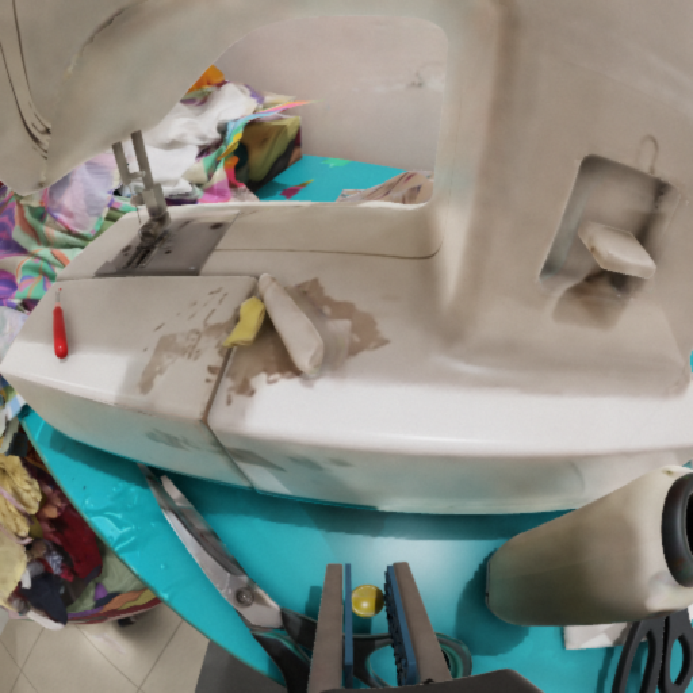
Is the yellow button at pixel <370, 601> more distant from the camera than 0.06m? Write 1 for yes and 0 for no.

1

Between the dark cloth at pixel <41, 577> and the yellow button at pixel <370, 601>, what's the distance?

It's about 0.877m.

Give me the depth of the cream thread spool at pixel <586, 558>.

0.074m or so.

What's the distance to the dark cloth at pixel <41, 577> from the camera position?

0.412m, roughly.

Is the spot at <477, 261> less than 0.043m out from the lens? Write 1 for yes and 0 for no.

0

